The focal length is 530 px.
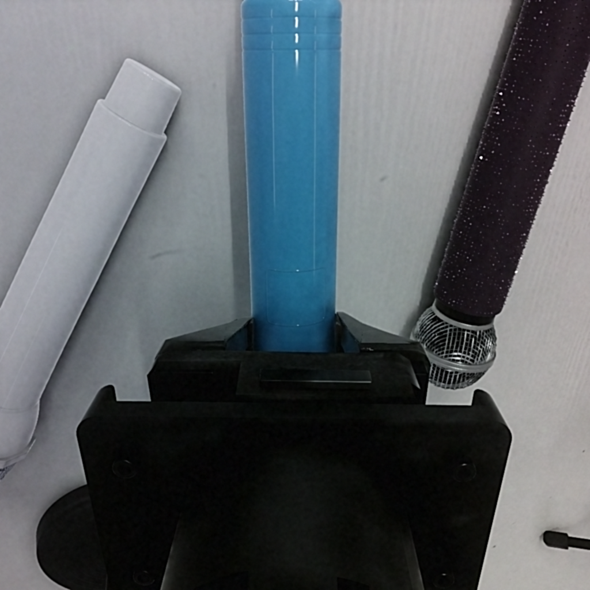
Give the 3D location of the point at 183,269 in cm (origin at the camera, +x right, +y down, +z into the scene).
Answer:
(-6.0, -1.4, 28.7)

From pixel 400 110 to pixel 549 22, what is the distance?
7.4 centimetres

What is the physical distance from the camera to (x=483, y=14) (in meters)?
0.26

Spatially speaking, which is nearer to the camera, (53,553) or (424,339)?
(424,339)

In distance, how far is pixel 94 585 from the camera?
37.7 centimetres

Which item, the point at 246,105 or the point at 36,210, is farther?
the point at 36,210

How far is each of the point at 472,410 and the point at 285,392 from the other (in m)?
0.04

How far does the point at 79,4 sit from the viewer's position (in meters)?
0.22

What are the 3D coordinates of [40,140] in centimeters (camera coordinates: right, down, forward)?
(-11.5, -7.0, 23.8)

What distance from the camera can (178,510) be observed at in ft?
0.44

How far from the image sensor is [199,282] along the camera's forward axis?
0.961ft

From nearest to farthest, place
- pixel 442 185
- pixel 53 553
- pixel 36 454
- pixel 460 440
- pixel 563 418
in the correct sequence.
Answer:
pixel 460 440
pixel 442 185
pixel 36 454
pixel 53 553
pixel 563 418

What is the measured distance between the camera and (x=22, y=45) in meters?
0.22

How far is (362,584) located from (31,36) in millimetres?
234

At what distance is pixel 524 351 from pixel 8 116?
34.9 centimetres

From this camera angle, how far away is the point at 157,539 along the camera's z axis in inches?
5.47

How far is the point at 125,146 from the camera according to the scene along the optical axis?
21.8 cm
